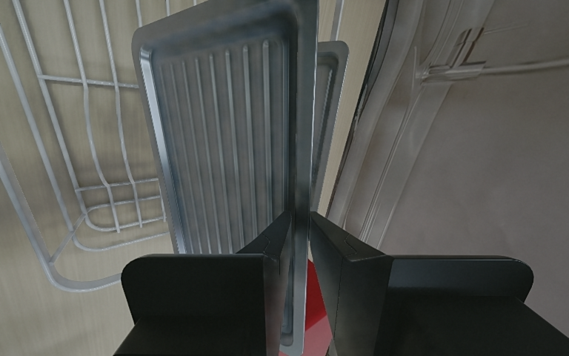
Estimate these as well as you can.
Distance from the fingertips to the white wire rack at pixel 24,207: 7.9 inches.
